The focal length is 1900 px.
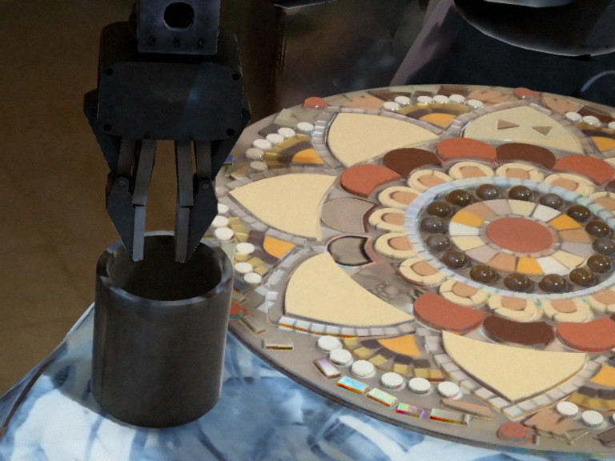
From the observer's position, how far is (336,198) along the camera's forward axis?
140.1 cm

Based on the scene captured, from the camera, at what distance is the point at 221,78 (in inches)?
40.96

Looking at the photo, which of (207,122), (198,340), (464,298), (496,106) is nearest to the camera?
(207,122)

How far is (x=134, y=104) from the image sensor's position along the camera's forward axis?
104.3cm

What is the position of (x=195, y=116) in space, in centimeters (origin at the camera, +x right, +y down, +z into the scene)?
(-6.2, -6.3, 105.1)

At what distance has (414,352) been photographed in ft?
4.044

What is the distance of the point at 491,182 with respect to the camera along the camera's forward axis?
56.41 inches

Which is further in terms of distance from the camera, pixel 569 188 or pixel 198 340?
pixel 569 188

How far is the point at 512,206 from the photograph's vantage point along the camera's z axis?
55.29 inches

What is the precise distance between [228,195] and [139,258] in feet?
0.935

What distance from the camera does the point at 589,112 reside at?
1.549 meters

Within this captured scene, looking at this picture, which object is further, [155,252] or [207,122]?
[155,252]

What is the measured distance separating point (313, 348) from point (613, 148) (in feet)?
1.256

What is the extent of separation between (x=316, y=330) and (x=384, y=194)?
191 millimetres

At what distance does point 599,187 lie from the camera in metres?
1.448

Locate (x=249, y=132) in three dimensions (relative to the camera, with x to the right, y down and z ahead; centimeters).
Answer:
(-4.5, -7.6, 147.7)

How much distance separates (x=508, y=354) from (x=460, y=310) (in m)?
0.055
